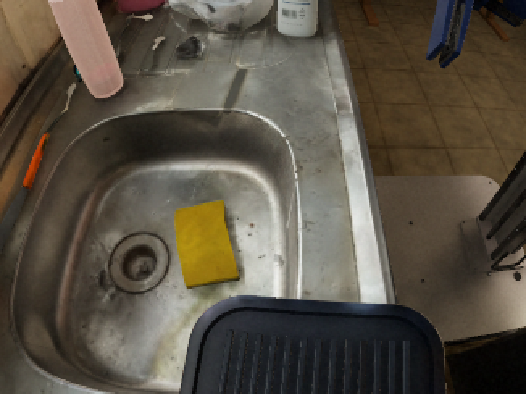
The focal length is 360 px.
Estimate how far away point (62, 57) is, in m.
0.541
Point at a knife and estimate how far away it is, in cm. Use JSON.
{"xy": [0, 233], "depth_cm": 34.7}
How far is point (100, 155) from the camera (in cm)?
49.8
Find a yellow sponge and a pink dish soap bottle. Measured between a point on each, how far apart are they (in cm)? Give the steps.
Yellow sponge: pixel (208, 259), depth ≈ 43.4 cm
Pink dish soap bottle: pixel (91, 60), depth ≈ 43.7 cm
Difference in the image plane ≈ 32.5 cm
Depth difference = 43.7 − 43.4 = 0.3 cm
Distance = √(difference in the image plane² + depth difference²) = √(32.5² + 0.3²) = 32.5 cm
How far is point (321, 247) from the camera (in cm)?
35.3
